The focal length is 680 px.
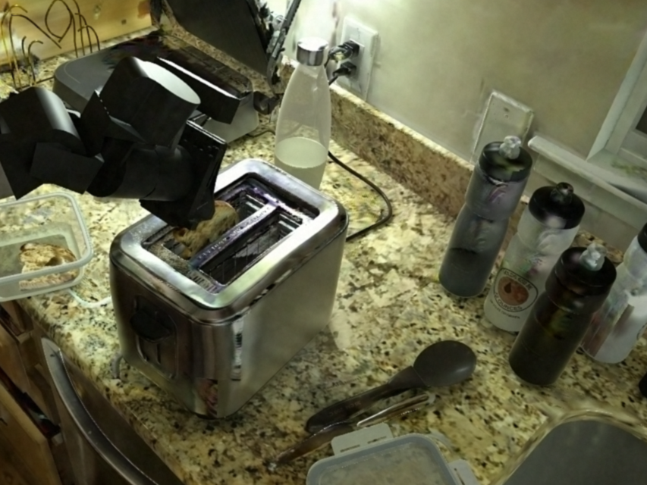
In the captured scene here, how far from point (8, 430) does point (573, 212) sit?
1.310 m

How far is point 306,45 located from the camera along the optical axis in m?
0.970

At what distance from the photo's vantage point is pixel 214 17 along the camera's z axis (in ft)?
3.999

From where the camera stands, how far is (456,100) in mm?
1092

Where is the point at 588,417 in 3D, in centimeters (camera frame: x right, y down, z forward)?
(35.6, 23.6, 91.2)

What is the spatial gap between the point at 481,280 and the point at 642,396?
10.46 inches

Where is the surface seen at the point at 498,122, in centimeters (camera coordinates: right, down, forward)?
(26.4, -18.1, 104.7)

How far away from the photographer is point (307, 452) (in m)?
0.801

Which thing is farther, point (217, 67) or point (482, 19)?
point (217, 67)

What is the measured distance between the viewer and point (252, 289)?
72.0 centimetres

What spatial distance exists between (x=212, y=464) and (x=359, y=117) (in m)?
0.684

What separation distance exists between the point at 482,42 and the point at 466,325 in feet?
1.355

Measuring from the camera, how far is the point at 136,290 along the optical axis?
73.8 cm

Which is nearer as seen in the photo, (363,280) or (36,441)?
(363,280)

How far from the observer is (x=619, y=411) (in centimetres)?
90.5

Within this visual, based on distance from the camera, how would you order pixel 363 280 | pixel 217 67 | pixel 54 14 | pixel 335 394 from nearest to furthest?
pixel 335 394, pixel 363 280, pixel 217 67, pixel 54 14

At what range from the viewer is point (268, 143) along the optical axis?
126.9cm
